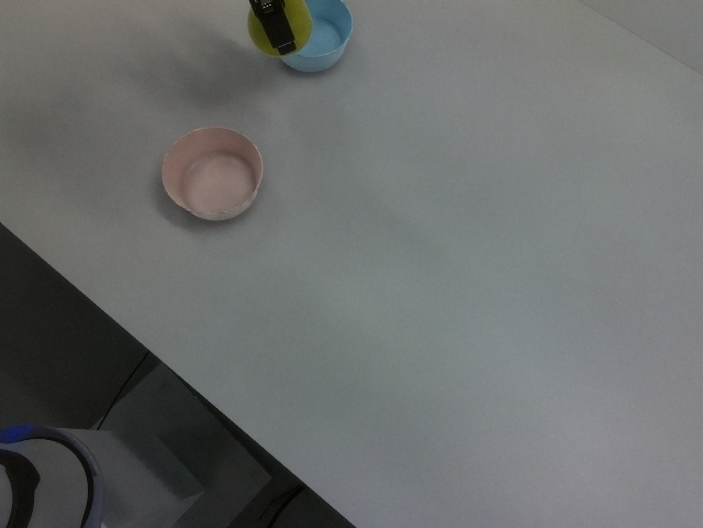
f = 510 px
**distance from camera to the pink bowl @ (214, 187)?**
approximately 64.7 centimeters

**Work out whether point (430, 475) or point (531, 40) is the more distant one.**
point (531, 40)

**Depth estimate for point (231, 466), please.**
approximately 122.6 centimeters

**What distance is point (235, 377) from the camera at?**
approximately 57.5 centimeters

